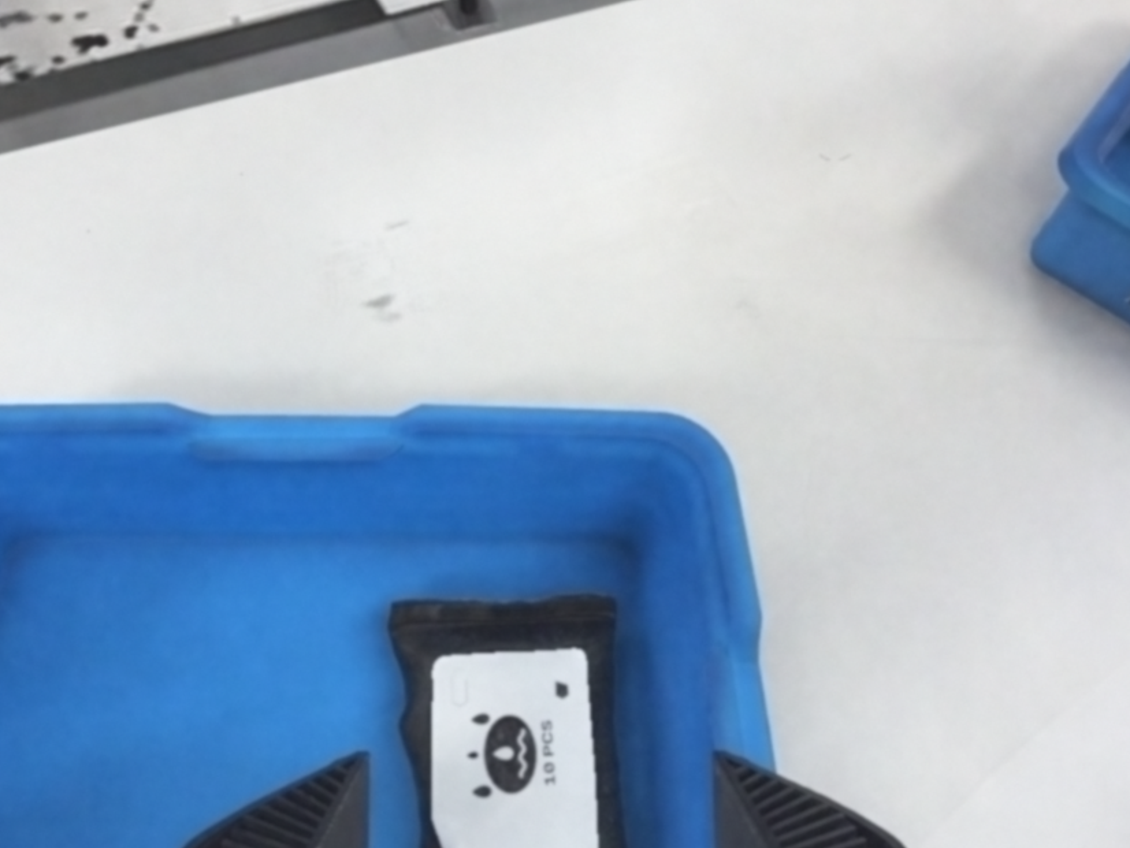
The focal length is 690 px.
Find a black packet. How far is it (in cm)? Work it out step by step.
Position in the image: (487, 795)
Edges: (405, 752), (618, 739)
Span in the image = √((618 − 405)² + (752 − 739)²) = 213 px
Real span ≈ 7.6 cm
Distance from the camera = focal length × real span / span in the image = 690 × 7.6 / 213 = 24.6 cm
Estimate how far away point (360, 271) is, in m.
0.379
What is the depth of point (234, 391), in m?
0.340
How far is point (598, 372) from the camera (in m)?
0.354
